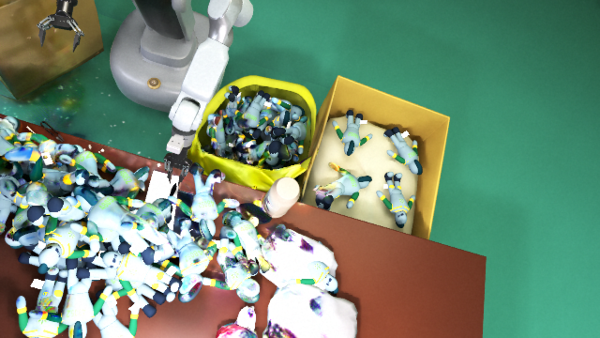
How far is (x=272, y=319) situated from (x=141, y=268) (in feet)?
1.49

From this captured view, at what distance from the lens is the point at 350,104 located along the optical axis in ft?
6.84

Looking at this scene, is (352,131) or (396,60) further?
(396,60)

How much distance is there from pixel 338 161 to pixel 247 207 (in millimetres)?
545

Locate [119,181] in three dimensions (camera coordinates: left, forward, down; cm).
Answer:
(61.5, 149.9, 4.3)

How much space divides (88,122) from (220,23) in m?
1.33

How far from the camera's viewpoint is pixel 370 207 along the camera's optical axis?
192.5cm

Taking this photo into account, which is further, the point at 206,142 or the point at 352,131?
the point at 206,142

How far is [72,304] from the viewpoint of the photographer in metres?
1.29

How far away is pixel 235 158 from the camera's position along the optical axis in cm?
215.6

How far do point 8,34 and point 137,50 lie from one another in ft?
1.77

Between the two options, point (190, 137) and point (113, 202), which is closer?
point (113, 202)

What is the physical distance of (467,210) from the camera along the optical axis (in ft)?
8.46

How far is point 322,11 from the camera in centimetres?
289.3

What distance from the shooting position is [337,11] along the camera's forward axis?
292.0 cm

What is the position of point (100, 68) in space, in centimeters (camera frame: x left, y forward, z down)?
(108.8, 240.3, -55.1)

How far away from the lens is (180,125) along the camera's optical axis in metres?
1.34
